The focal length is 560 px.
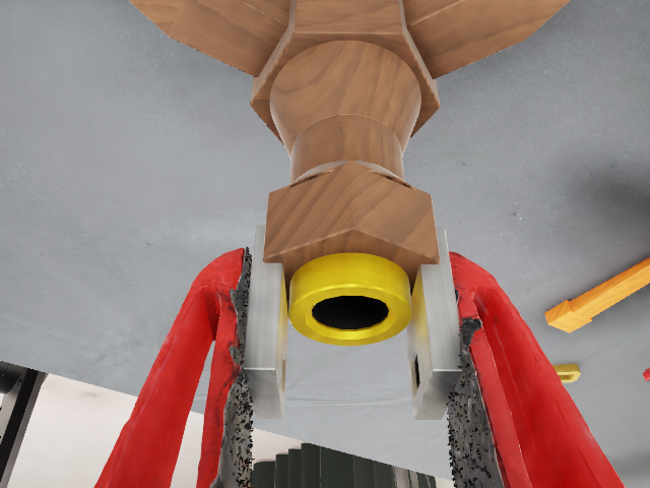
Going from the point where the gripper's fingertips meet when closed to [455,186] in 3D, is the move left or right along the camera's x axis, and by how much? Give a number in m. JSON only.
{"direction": "right", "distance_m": 0.051}

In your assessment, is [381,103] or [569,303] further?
[569,303]

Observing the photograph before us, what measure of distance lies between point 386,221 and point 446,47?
0.05 metres

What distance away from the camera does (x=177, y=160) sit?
224mm

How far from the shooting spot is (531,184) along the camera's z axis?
0.24 m

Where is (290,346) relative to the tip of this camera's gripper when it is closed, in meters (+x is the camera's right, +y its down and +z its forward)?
(-0.025, 0.056, 0.246)

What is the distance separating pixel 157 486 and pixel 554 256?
0.815 feet

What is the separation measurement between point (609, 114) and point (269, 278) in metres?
0.18

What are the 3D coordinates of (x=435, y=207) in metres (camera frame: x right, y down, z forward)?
(0.049, -0.016, 0.250)

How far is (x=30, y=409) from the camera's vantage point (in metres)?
0.61

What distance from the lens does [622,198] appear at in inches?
9.75

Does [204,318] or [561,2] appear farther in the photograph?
[561,2]

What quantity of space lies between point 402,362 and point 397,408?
3.09 inches

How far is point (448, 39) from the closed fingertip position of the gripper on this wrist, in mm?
55

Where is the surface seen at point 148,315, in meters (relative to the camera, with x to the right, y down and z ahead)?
(-0.099, 0.040, 0.318)

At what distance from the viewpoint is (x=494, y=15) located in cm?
11.1

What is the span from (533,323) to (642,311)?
61 millimetres

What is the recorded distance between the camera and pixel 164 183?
0.769 feet

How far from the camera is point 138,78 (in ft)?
0.64

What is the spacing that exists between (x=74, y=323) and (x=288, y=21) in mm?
266

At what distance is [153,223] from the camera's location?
0.25 m

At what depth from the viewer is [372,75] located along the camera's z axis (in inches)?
4.23

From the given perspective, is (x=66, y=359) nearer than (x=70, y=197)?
No

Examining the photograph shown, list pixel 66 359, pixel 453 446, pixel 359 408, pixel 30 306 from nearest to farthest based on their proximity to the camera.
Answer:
pixel 453 446
pixel 30 306
pixel 66 359
pixel 359 408

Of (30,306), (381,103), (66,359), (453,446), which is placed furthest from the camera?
(66,359)

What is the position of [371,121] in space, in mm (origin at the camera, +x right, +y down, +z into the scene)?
(9, -23, 104)

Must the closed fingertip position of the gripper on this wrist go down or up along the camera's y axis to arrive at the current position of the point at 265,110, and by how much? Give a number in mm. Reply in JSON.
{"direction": "up", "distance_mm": 36}
